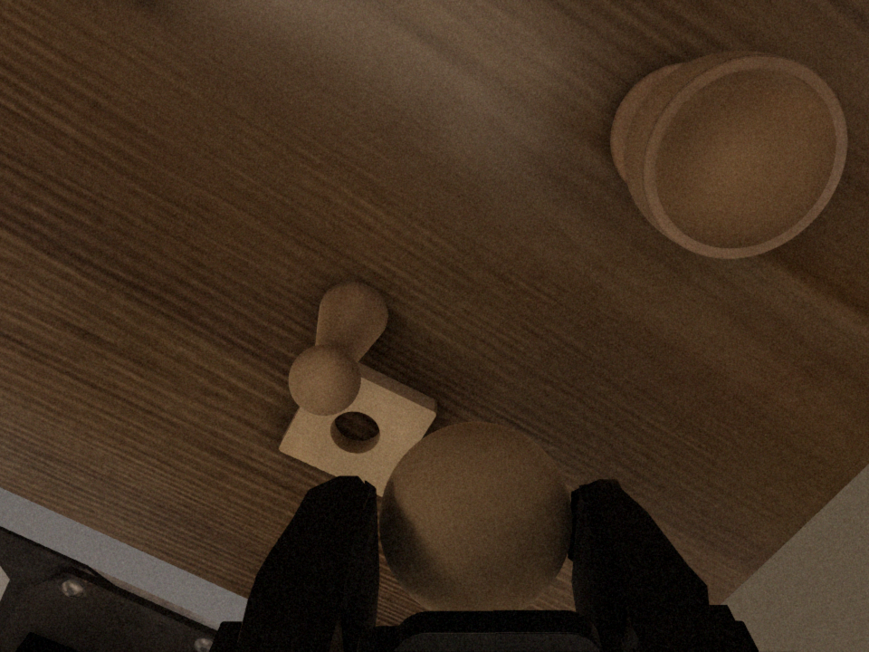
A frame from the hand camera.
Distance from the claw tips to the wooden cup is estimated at 5.0 inches.
